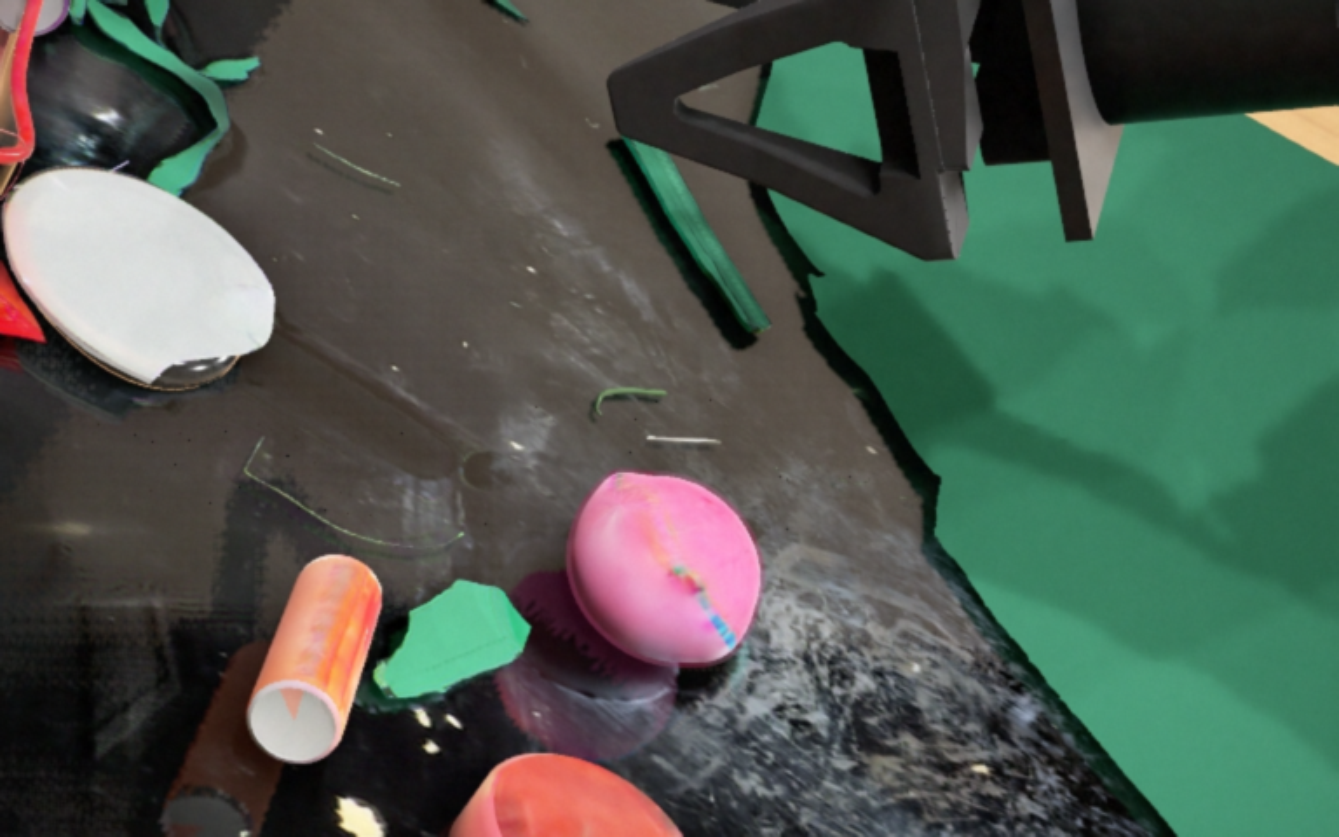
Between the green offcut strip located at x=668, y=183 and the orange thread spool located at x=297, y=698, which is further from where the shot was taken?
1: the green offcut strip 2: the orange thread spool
1: the green offcut strip

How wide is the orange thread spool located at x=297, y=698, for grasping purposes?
19 millimetres

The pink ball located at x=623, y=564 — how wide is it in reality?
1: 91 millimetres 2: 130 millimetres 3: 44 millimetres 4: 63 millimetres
3: 44 millimetres

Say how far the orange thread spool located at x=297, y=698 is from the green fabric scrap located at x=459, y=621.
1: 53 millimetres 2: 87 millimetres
2: 87 millimetres

